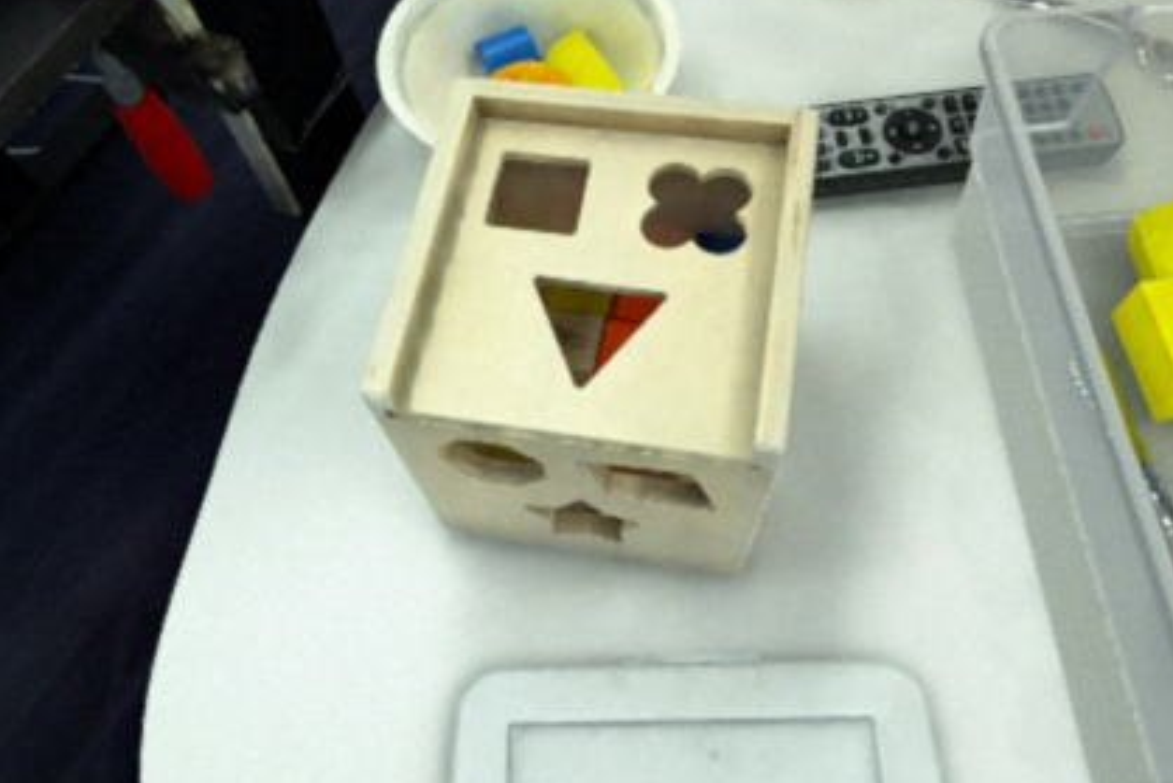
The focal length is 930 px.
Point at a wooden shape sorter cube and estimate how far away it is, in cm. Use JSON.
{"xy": [700, 380], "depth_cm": 31.4}
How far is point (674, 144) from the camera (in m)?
0.353
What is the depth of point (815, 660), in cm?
40.2
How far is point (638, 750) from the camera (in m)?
0.388
